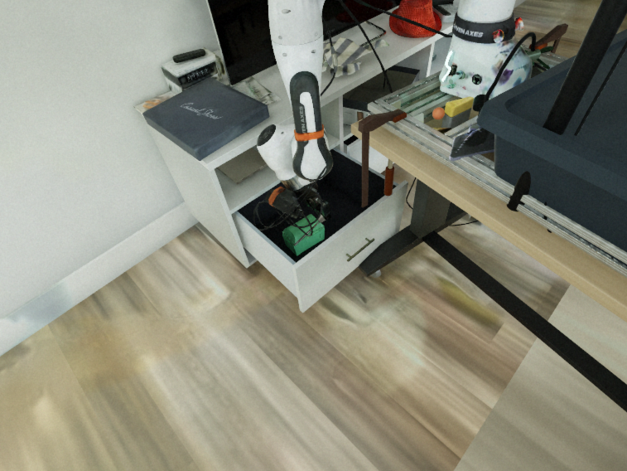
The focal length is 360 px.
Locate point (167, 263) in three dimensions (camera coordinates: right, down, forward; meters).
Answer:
(-0.639, 0.122, 1.558)

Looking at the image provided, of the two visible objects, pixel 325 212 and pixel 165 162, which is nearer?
pixel 325 212

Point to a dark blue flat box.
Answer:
(220, 118)

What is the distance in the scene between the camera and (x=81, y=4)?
3.293 ft

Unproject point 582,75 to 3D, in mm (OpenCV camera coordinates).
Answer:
(341, -203, 452)

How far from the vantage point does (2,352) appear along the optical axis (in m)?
1.334

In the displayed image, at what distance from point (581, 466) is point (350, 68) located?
1382 mm

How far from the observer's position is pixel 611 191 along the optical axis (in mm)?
458

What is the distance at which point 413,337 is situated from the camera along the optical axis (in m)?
1.246

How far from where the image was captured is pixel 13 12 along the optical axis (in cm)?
91.5

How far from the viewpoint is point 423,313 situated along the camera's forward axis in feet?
4.272

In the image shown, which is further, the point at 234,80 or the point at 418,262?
the point at 418,262

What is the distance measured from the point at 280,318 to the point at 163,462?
56.0 centimetres

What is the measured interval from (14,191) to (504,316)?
1679 mm

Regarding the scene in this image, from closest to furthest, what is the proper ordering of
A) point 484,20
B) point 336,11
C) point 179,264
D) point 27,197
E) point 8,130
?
1. point 484,20
2. point 8,130
3. point 27,197
4. point 336,11
5. point 179,264

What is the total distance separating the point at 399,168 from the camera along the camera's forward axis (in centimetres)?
183.7

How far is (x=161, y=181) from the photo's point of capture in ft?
4.829

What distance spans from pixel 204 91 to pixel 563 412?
149.6 cm
